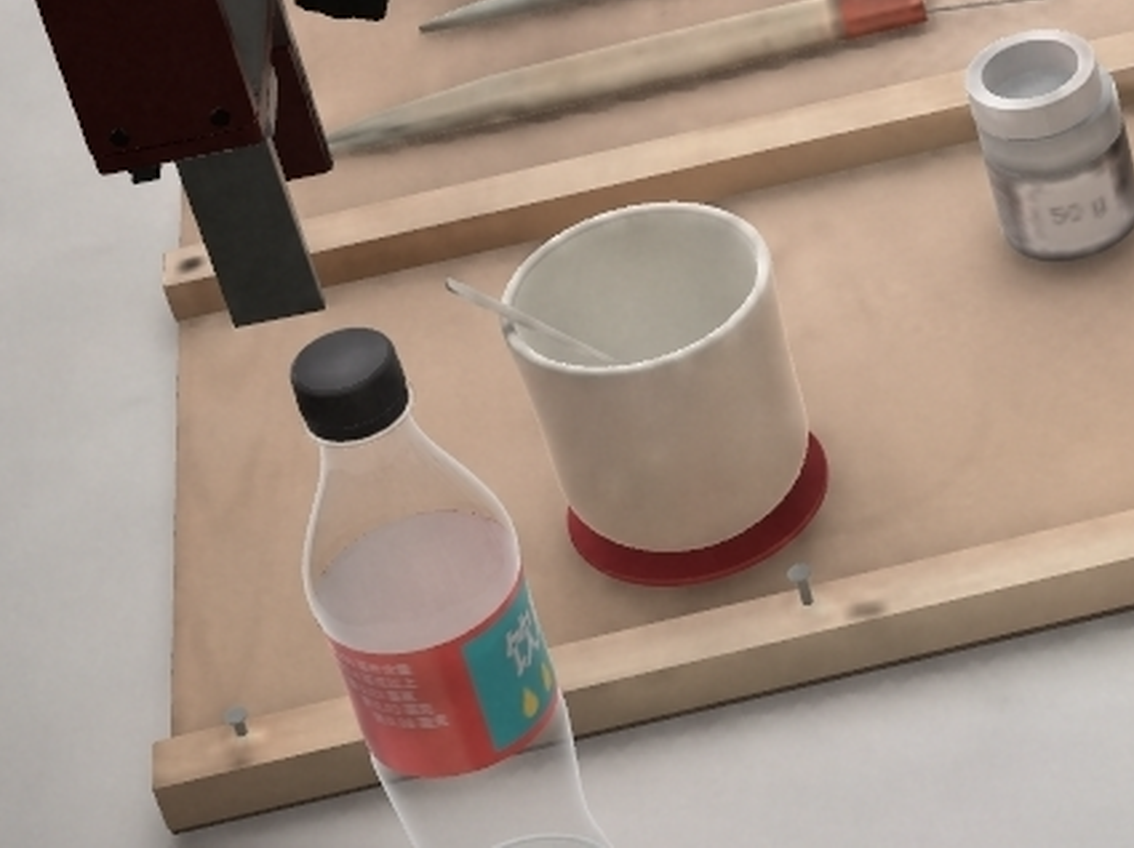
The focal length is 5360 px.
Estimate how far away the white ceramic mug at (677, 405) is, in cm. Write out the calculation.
Real size: about 11.5 cm
Opposite edges: (606, 213), (727, 538)
Size in pixels = sqrt((727 - 606)^2 + (538 - 213)^2) = 347 px
Distance = focal length * real size / size in pixels = 5360 * 11.5 / 347 = 177.6 cm
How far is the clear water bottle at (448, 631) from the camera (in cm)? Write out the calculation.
Real size: about 5.8 cm
Opposite edges: (338, 666), (533, 606)
Size in pixels = sqrt((533 - 338)^2 + (666 - 606)^2) = 204 px
Distance = focal length * real size / size in pixels = 5360 * 5.8 / 204 = 152.4 cm
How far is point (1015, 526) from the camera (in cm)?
172.5
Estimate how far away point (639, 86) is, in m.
1.967
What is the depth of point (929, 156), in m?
1.899
